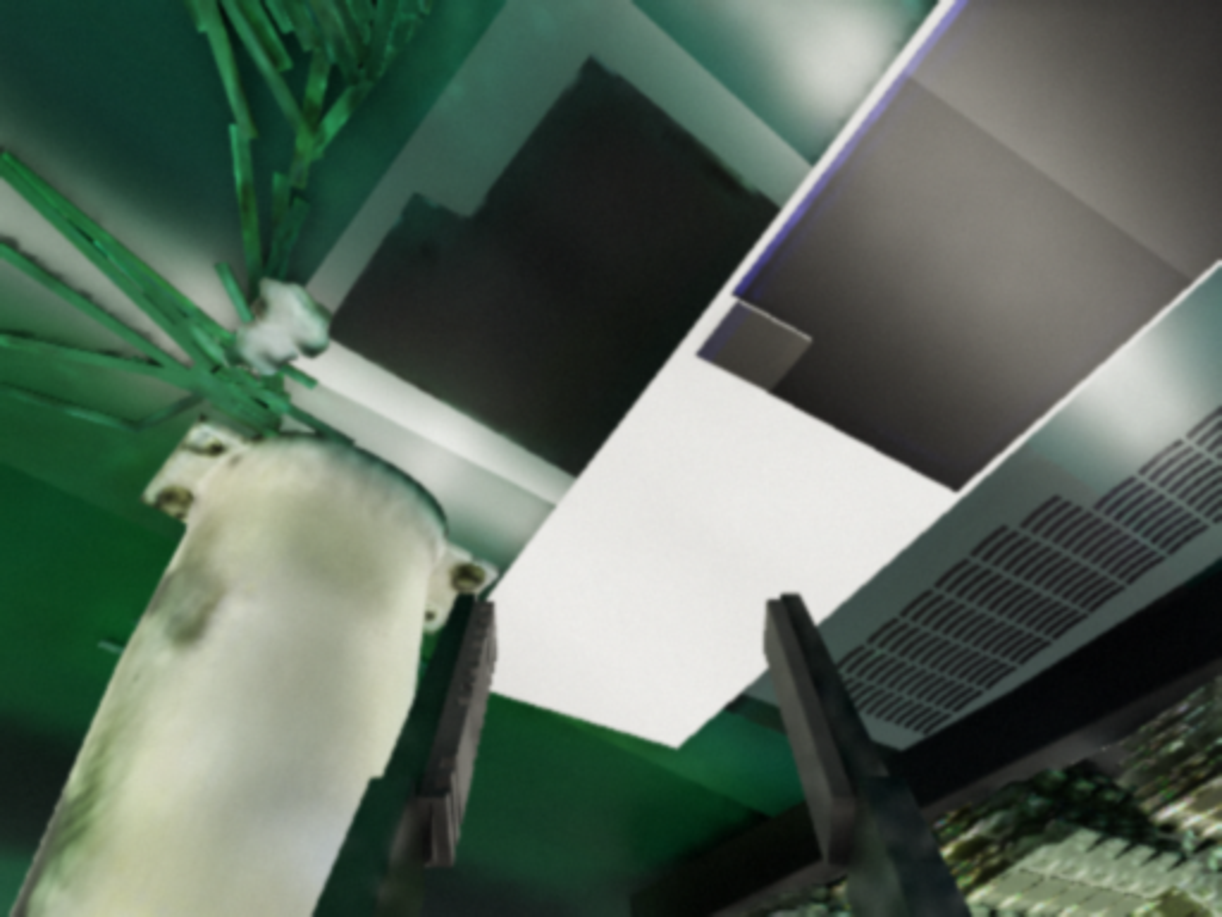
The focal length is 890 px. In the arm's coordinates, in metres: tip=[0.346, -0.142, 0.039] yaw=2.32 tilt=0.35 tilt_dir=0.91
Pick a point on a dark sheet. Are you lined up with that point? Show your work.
Dark sheet: at (612, 130)
Spot straight below the gripper: (603, 365)
Offset right in the picture ≈ 0.002 m
Offset up in the picture ≈ 0.062 m
Picture right, in the arm's axes = (cos(yaw), sin(yaw)) = (cos(2.32), sin(2.32)) = (-0.681, 0.732)
Picture up, in the arm's axes = (-sin(yaw), cos(yaw)) = (-0.732, -0.681)
Move = offset right · picture right + offset up · picture up = 0.002 · (-0.681, 0.732) + 0.062 · (-0.732, -0.681) = (-0.047, -0.041) m
New position = tip + move = (0.346, -0.142) + (-0.047, -0.041) = (0.299, -0.183) m
Distance to move = √((-0.047)² + (-0.041)²) = 0.062 m
Lined up (within 0.02 m)? 0.062 ≥ 0.02, so no
